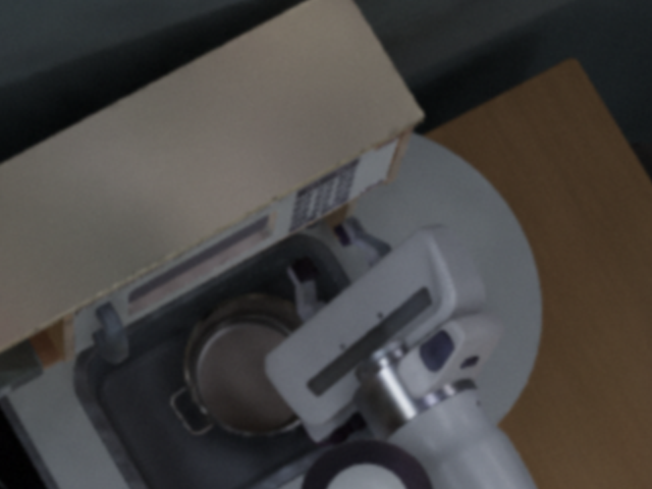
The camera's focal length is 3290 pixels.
Between the microwave door @ column 104, row 322 and the surface at column 412, row 214, how far is it, in centimeters? Return JSON. -> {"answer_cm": 50}
The microwave door @ column 104, row 322 vs the surface at column 41, row 410, which is nearer the lens? Return JSON. -> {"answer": "microwave door @ column 104, row 322"}
Estimate the distance from the camera to the surface at column 530, row 202. Report lengths in centimeters. Return JSON. -> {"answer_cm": 327}
Give an estimate of the distance between the surface at column 41, row 410 and the surface at column 530, row 292. Report lengths in centimeters. Return JSON. -> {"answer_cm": 42}
Which is further off, the surface at column 324, row 479 or the surface at column 384, row 41? Return JSON. -> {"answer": "surface at column 384, row 41"}
What's the depth to the surface at column 530, row 292, in centimeters? Return JSON. -> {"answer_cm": 275}
I'd like the distance from the camera to the surface at column 68, row 435. Report lengths in centimeters. Return JSON. -> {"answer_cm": 269}
Tell me the distance between the camera and the surface at column 412, row 214. Report lengths in centimeters. Return JSON. -> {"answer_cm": 276}
